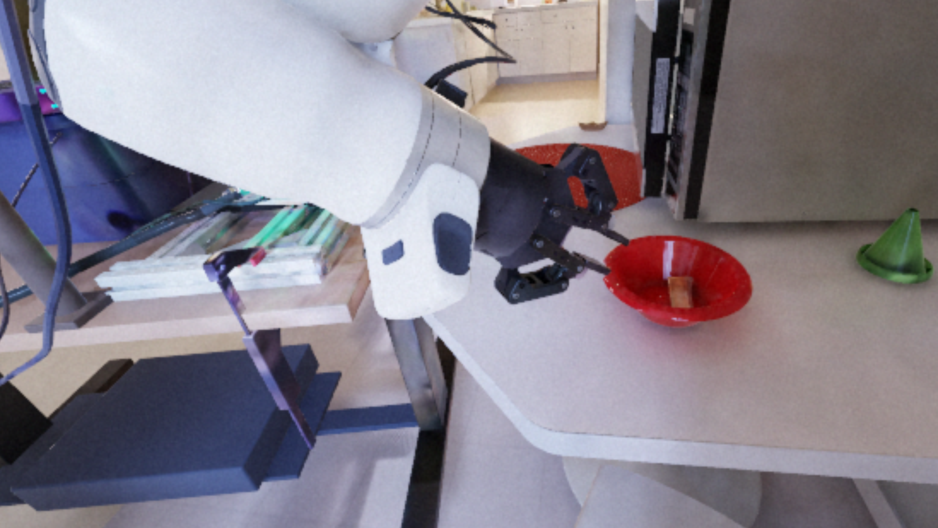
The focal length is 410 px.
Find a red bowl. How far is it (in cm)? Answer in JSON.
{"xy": [648, 289], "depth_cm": 48.7}
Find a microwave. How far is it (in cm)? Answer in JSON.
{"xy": [855, 65], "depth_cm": 45.4}
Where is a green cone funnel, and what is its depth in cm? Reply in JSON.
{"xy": [897, 252], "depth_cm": 46.8}
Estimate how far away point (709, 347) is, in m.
0.405
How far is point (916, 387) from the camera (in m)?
0.352
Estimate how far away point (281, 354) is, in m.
0.555
